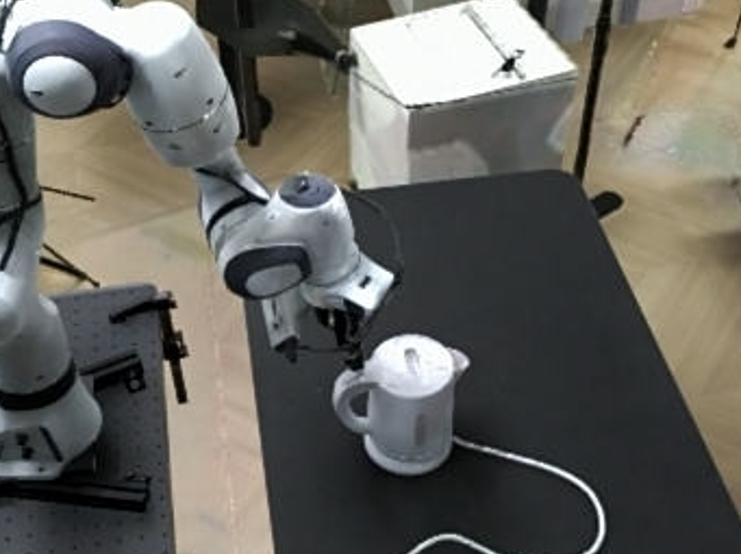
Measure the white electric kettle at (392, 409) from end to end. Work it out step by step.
Physical size ≈ 19.0 cm
Opposite edges: (382, 453), (411, 335)
Size in the image = sqrt((411 - 382)^2 + (453 - 335)^2) = 122 px
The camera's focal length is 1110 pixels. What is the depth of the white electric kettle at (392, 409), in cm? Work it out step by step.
Distance from the camera = focal length * physical size / size in the image = 1110 * 19.0 / 122 = 172.9 cm
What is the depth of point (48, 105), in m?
1.072
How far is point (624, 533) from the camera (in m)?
1.631
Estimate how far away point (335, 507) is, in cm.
167.3
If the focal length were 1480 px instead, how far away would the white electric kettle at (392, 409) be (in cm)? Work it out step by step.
Distance from the camera = focal length * physical size / size in the image = 1480 * 19.0 / 122 = 230.5 cm
